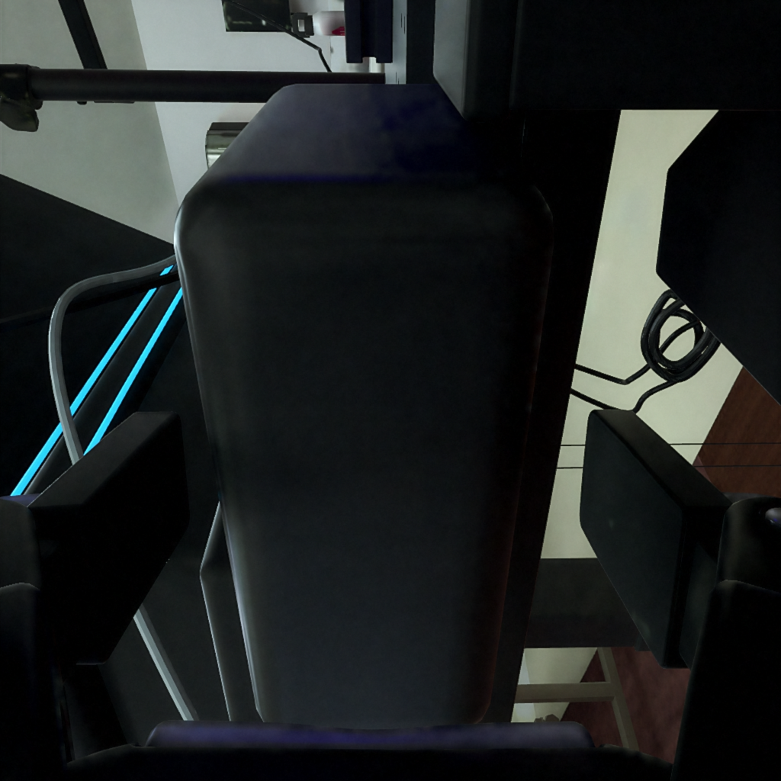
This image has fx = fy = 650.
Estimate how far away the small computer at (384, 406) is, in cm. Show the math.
Real size ≈ 4.7 cm
Edges: (202, 406), (531, 406)
Size in pixels = 531 - 202 = 329 px
Depth = focal length * real size / size in pixels = 650 * 4.7 / 329 = 9.3 cm
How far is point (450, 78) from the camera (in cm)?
11.5
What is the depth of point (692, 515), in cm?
7.4
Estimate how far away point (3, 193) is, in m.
0.486
